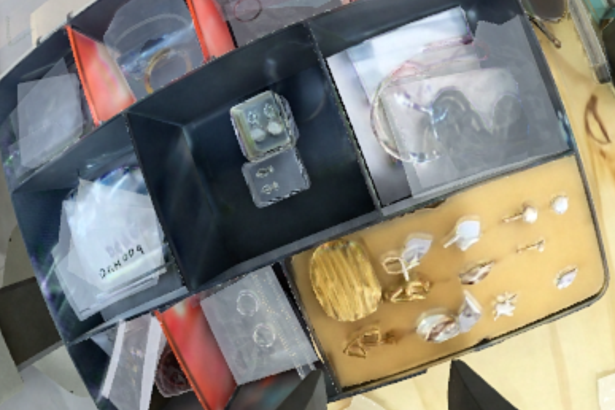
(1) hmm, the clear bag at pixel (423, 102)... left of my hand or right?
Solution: right
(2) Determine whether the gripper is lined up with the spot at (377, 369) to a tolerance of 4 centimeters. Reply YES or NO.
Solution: YES.
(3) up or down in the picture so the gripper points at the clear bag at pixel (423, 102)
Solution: up
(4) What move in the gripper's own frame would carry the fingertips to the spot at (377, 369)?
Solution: Left 0.2 centimeters, down 1.7 centimeters, forward 2.5 centimeters.
